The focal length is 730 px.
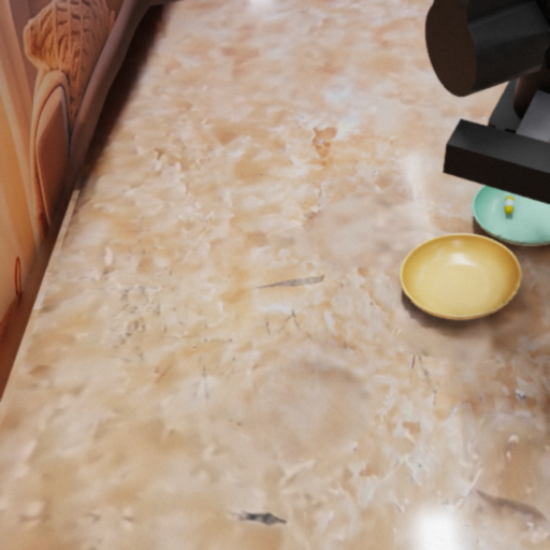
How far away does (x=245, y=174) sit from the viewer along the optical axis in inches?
31.50

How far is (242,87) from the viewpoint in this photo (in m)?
0.936

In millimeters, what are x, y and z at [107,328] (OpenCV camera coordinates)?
(-152, 49, 668)

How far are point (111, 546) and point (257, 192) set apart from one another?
0.391 metres

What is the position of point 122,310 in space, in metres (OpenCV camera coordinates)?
(-0.141, 0.033, 0.681)

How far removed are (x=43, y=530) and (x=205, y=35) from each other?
2.473 feet

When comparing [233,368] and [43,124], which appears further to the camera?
[43,124]

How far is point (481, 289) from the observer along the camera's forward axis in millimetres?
615

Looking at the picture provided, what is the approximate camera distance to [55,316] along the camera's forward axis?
2.272 ft

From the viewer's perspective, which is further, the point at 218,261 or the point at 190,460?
the point at 218,261

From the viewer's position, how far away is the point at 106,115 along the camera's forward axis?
948mm

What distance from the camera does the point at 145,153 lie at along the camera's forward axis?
0.867 metres

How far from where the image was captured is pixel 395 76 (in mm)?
888

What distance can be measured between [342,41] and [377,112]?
0.186m

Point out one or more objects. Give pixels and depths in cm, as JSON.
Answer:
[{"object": "yellow round dish", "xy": [485, 283], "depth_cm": 62.0}]

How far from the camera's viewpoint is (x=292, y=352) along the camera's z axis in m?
0.608

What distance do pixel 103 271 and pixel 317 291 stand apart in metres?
0.221
